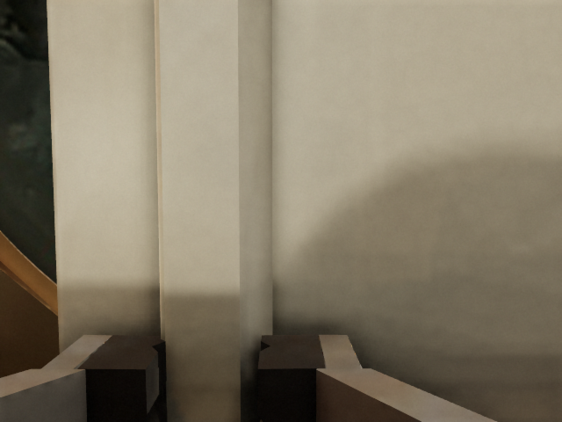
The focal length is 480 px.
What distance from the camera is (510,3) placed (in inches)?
3.11

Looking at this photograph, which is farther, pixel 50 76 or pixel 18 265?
pixel 18 265

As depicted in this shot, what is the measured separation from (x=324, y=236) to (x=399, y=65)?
32 millimetres

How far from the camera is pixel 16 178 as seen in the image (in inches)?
6.95

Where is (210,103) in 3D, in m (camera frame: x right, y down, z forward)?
(-0.011, -0.017, 0.073)

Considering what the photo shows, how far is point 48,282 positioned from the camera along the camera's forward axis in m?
0.203

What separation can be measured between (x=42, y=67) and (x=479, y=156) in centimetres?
15.9

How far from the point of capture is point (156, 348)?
7.5 centimetres

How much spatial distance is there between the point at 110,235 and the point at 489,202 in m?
0.065

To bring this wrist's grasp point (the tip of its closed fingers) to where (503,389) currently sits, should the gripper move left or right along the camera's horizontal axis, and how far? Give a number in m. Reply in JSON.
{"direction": "right", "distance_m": 0.050}

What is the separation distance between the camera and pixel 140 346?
74 millimetres

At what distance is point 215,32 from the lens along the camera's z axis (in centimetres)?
7.3

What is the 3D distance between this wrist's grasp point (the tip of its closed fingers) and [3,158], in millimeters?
138

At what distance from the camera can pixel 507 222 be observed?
8.2 centimetres

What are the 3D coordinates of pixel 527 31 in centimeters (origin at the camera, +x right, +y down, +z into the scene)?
(4.1, -3.0, 7.9)

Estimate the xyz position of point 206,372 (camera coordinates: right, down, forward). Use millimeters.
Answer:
(-12, 26, 77)

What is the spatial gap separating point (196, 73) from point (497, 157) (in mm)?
52

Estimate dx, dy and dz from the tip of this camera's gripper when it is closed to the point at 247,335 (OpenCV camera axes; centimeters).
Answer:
(0.5, -0.9, -0.7)

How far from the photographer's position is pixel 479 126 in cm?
8.1

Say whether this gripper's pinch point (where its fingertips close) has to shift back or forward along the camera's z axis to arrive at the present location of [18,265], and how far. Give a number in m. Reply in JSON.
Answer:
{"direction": "forward", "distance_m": 0.117}

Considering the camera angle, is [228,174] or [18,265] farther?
[18,265]

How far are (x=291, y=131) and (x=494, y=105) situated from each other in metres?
0.035

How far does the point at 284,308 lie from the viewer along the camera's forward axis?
83 millimetres

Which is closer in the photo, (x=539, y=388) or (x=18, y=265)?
(x=539, y=388)
